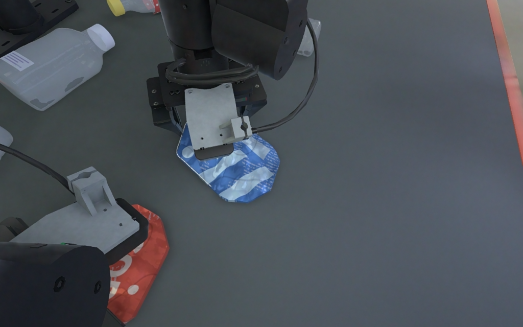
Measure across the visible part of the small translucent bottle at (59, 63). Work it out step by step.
True span ≈ 16.2 cm
Edge pixels: (9, 90), (111, 36)
Apparent span = sqrt((111 - 9)^2 + (90 - 36)^2) = 115 px
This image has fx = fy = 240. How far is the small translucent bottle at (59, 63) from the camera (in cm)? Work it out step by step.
Depth = focal length * true span / apparent span = 240 * 16.2 / 115 = 33.8 cm
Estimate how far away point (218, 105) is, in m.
0.26
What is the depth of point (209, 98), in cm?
25.8
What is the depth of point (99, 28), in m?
0.39
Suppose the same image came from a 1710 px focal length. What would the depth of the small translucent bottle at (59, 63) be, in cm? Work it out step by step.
Depth = focal length * true span / apparent span = 1710 * 16.2 / 115 = 240.9 cm
